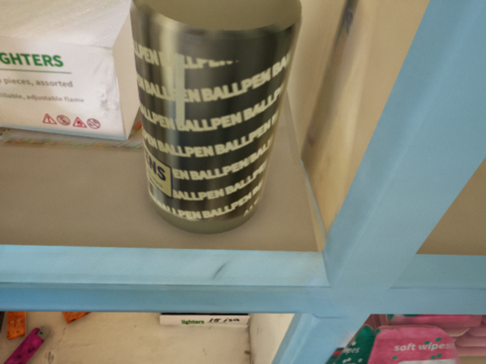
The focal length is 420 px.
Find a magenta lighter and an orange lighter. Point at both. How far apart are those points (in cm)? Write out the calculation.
Magenta lighter: at (27, 346), depth: about 58.3 cm
Orange lighter: at (13, 330), depth: about 59.6 cm
Gap across the image: about 3.2 cm
Depth gap = 59.6 - 58.3 = 1.3 cm
Distance = sqrt(gap across the image^2 + depth gap^2) = sqrt(3.2^2 + 1.3^2) = 3.5 cm
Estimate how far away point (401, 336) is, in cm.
48.6
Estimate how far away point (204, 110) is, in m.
0.21
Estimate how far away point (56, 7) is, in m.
0.31
